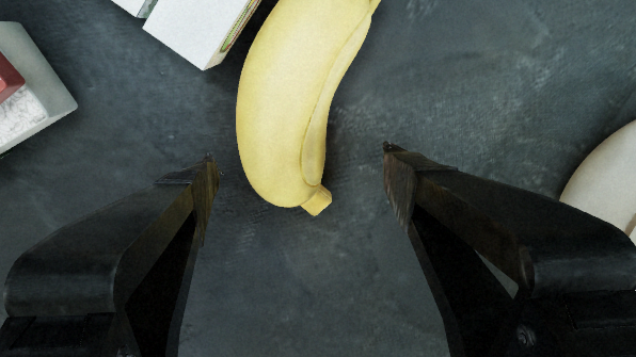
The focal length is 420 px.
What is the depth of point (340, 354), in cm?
20.2
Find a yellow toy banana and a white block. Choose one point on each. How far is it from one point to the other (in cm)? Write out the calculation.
Yellow toy banana: at (300, 81), depth ≈ 12.9 cm
White block: at (219, 2), depth ≈ 11.9 cm
Offset across the image ≈ 3.1 cm
Depth offset = 12.9 - 11.9 = 1.0 cm
Total distance = √(offset across the image² + depth offset²) = √(3.1² + 1.0²) = 3.3 cm
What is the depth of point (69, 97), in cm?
16.0
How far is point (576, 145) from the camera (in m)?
0.172
